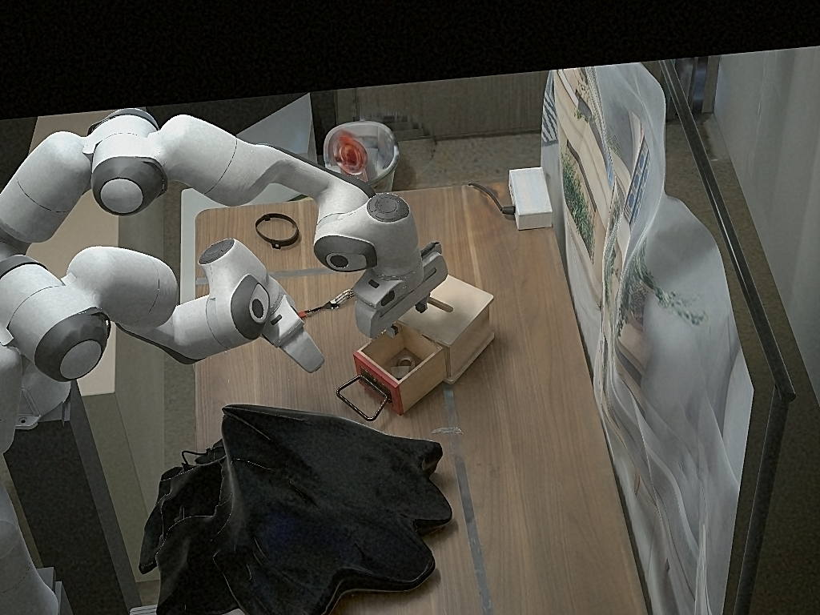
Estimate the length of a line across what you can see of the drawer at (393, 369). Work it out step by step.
Real size ≈ 19.5 cm
Edges: (350, 407), (431, 338)
Size in pixels = √((431 - 350)² + (407 - 338)²) = 106 px
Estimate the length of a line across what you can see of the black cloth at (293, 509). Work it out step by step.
Real size ≈ 53.4 cm
Edges: (153, 509), (451, 509)
Size in pixels = 451 - 153 = 298 px
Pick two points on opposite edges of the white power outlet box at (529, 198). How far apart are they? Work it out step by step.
Real size ≈ 7.6 cm
Edges: (512, 202), (549, 194)
Size in pixels = √((549 - 512)² + (202 - 194)²) = 38 px
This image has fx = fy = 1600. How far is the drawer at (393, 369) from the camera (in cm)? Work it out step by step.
Depth = focal length × real size / size in pixels = 1600 × 19.5 / 106 = 294.3 cm
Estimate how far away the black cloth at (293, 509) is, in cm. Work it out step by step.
Depth = focal length × real size / size in pixels = 1600 × 53.4 / 298 = 286.7 cm
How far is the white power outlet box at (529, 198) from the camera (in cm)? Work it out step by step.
Depth = focal length × real size / size in pixels = 1600 × 7.6 / 38 = 320.0 cm
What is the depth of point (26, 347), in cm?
225.1
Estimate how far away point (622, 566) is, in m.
2.696
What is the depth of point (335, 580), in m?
2.608
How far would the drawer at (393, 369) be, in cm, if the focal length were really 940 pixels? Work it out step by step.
Depth = focal length × real size / size in pixels = 940 × 19.5 / 106 = 172.9 cm
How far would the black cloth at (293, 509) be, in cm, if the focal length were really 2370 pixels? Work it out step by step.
Depth = focal length × real size / size in pixels = 2370 × 53.4 / 298 = 424.7 cm
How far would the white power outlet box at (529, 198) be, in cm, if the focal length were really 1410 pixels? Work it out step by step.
Depth = focal length × real size / size in pixels = 1410 × 7.6 / 38 = 282.0 cm
